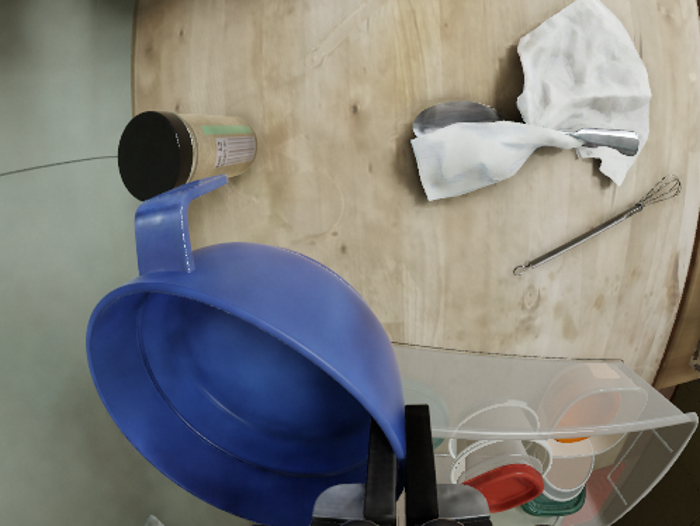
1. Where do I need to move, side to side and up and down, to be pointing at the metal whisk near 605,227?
right: 166 millimeters, up: 17 millimeters
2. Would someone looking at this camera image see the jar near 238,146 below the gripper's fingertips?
no
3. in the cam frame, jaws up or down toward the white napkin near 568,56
up
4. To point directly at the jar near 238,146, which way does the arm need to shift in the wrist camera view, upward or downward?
up
